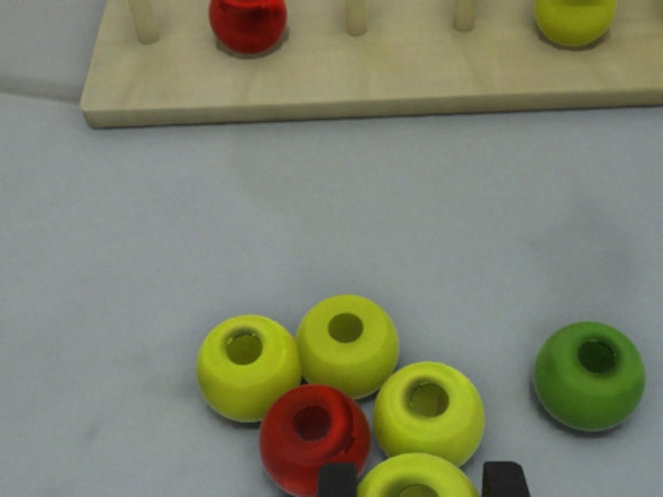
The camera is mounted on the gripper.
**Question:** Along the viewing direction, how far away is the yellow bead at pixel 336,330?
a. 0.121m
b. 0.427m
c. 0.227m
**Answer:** c.

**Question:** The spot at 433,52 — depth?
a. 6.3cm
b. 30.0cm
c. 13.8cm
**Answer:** b.

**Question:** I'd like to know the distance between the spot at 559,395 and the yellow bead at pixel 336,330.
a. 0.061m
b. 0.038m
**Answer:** a.

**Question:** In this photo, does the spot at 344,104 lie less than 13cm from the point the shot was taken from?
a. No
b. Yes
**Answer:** a.

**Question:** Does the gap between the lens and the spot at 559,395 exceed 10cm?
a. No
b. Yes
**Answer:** b.

